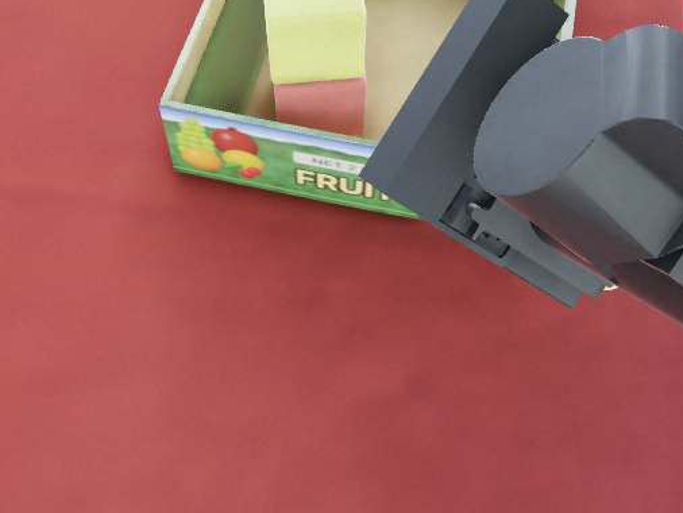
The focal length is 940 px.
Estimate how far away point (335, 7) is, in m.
0.567
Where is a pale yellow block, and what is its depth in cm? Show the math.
Pixel: (297, 26)
Endpoints: (266, 18), (365, 10)
Apparent size = √((365 − 266)² + (18 − 10)²) = 99 px
Physical size ≈ 6.0 cm
Depth = focal length × physical size ÷ apparent size = 940 × 6.0 ÷ 99 = 57.0 cm
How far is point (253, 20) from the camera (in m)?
0.696
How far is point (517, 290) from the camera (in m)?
0.603
